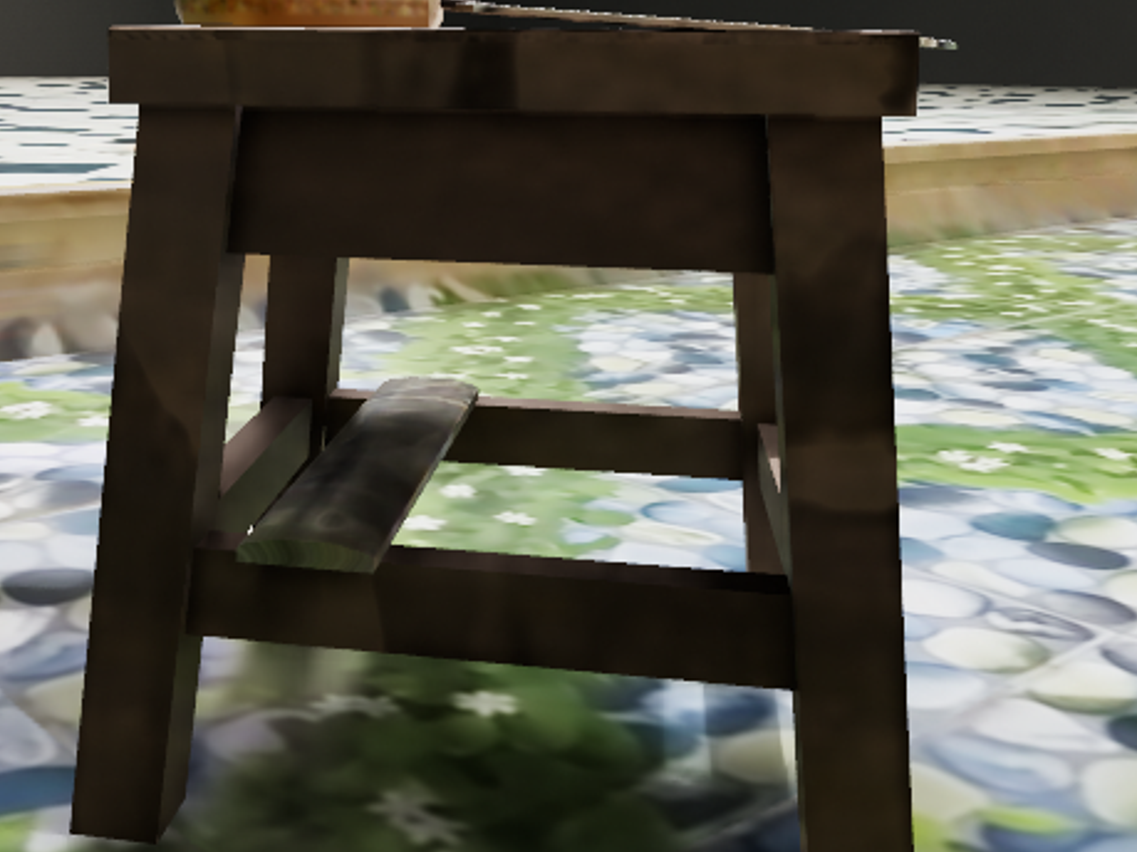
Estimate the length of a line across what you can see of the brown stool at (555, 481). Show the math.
True size ≈ 24.4 cm
Opposite edges: (104, 479), (898, 484)
Size in the image = sqrt((898 - 104)^2 + (484 - 479)^2) = 794 px
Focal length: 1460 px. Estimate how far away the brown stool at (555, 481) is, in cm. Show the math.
Depth = focal length * true size / size in the image = 1460 * 24.4 / 794 = 44.9 cm
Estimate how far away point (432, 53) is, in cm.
43.7
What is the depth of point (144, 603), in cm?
47.2
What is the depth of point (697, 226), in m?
0.440
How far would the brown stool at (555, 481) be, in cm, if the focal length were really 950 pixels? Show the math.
Depth = focal length * true size / size in the image = 950 * 24.4 / 794 = 29.2 cm
